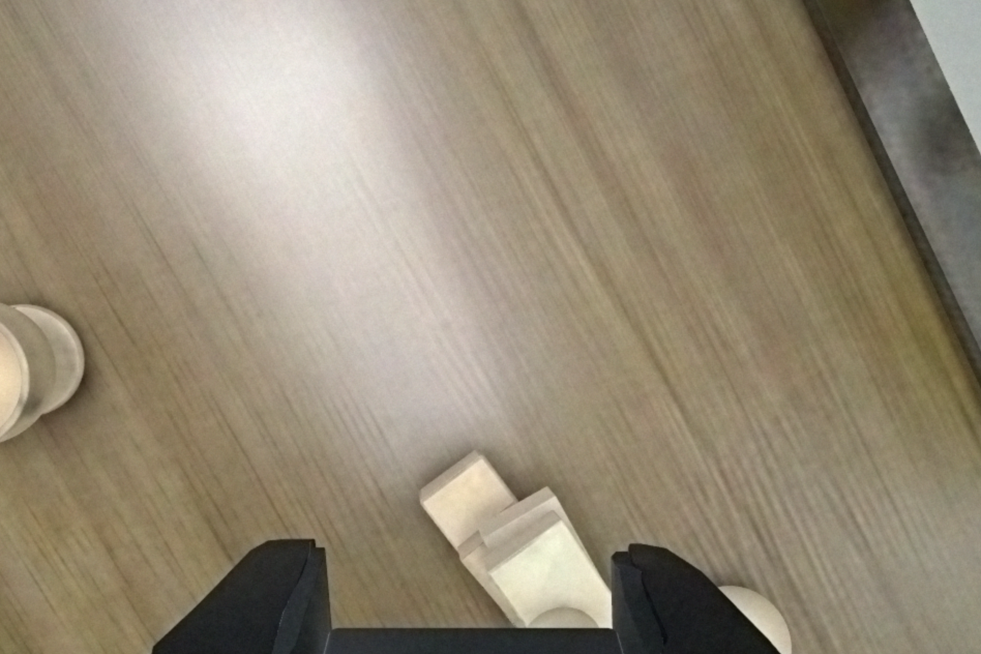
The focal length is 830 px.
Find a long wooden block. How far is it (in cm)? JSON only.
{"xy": [476, 481], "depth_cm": 31.6}
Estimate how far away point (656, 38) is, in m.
0.327
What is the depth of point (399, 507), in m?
0.329
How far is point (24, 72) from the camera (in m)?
0.303
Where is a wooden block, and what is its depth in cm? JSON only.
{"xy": [555, 567], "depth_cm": 27.6}
